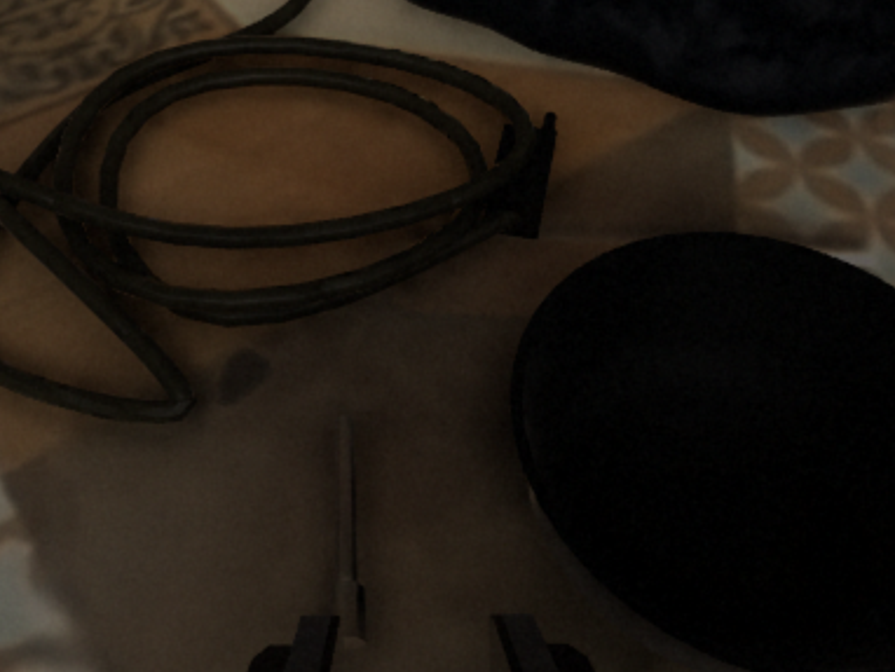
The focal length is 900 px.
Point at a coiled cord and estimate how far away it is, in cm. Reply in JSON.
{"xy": [528, 151], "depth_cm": 26.3}
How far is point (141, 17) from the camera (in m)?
0.329
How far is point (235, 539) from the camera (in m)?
0.210
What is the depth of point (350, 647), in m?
0.195
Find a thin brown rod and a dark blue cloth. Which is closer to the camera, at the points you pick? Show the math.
Thin brown rod: pixel (343, 598), depth: about 19.5 cm
Dark blue cloth: pixel (814, 19), depth: about 29.4 cm
Depths: 19.5 < 29.4
Closer to the camera: thin brown rod
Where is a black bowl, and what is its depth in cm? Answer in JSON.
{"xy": [748, 542], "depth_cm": 20.5}
